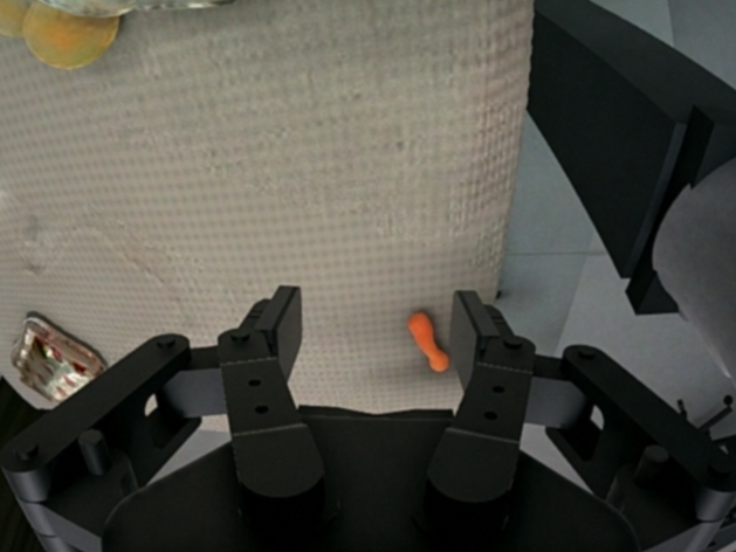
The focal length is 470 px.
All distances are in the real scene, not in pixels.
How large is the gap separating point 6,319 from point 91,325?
0.13 m

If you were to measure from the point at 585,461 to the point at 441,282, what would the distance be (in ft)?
0.84

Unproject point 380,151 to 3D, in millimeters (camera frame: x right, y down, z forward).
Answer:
(8, -75, 275)

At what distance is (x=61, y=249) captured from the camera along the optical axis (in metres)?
0.34

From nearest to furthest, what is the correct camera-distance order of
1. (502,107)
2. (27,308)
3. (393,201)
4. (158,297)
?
(502,107), (393,201), (158,297), (27,308)

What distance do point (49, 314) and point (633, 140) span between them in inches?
21.97

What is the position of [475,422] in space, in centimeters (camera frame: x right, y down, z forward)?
(1.8, 2.5, 7.5)

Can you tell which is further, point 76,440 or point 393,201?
point 393,201

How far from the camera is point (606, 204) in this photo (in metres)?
0.37

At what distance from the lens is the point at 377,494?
0.220ft

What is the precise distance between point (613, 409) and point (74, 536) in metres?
0.11

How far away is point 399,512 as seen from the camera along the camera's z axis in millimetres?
63

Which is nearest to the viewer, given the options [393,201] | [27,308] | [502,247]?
[393,201]

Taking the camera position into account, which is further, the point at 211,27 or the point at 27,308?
the point at 27,308

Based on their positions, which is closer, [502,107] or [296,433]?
[296,433]

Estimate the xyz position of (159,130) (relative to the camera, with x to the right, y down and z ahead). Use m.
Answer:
(-0.132, -0.091, 0.265)

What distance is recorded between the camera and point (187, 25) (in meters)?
0.22

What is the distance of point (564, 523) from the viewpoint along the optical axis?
5.9 centimetres

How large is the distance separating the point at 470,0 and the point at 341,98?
9.2 centimetres

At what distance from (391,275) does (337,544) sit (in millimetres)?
291

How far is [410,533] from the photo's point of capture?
0.06m

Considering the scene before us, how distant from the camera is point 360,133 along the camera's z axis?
0.27 m

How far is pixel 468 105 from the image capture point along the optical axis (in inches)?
9.90
